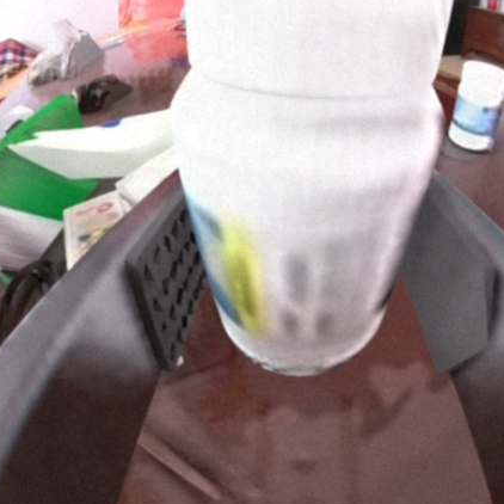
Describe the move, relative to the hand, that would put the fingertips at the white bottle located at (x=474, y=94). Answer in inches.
5.8 inches to the right, 0.6 inches up, 7.3 inches forward
